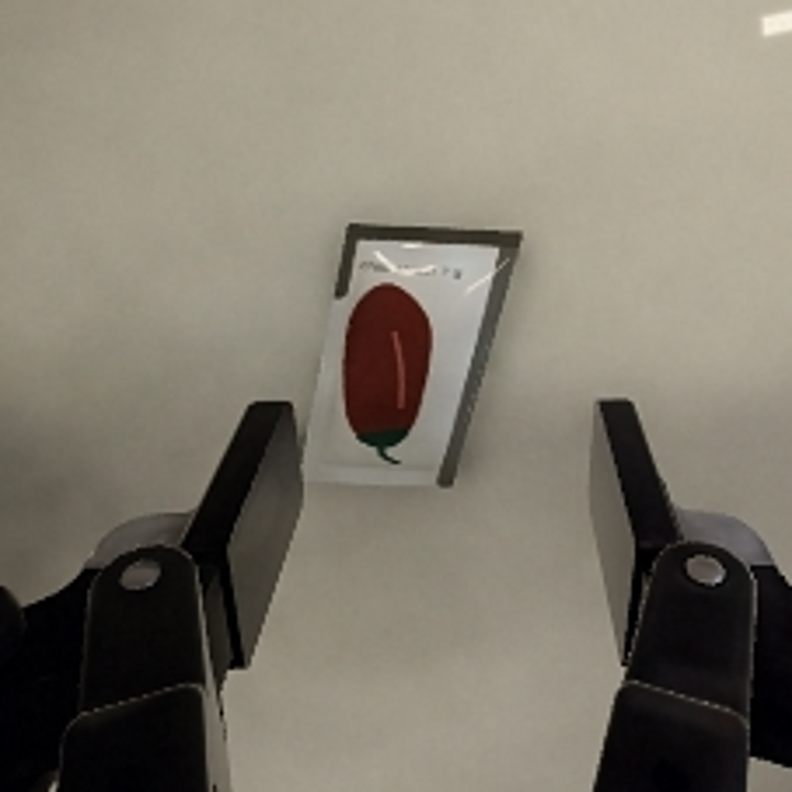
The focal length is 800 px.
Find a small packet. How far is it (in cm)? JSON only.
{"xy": [423, 333], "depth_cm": 16.6}
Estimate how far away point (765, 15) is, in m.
0.150
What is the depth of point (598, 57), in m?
0.153
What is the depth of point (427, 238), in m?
0.163
